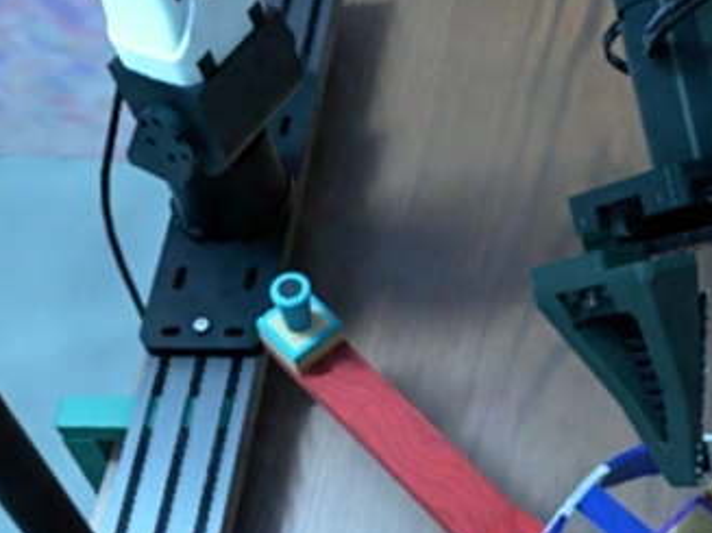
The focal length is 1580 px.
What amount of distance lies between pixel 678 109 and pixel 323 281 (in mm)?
448

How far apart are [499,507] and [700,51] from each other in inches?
12.94

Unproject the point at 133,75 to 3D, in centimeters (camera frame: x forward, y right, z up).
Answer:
(78.0, -10.8, 9.4)

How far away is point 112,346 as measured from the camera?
6.148ft

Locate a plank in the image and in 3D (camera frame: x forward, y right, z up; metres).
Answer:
(410, 462), at (0.778, 0.027, -0.096)

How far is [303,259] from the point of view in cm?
93.6

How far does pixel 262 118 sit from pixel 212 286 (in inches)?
4.42

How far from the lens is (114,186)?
2.04m

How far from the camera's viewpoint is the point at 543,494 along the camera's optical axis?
0.81 m

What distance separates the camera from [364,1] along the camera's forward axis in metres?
1.07

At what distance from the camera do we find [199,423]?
0.83m

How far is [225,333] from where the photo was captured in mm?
850

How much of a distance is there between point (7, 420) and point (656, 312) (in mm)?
290

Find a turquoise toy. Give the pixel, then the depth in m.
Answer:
(303, 333), 0.807 m

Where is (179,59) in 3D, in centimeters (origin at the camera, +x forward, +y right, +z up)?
(75.0, -8.3, 9.8)

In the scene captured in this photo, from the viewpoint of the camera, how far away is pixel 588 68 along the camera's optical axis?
3.259 feet
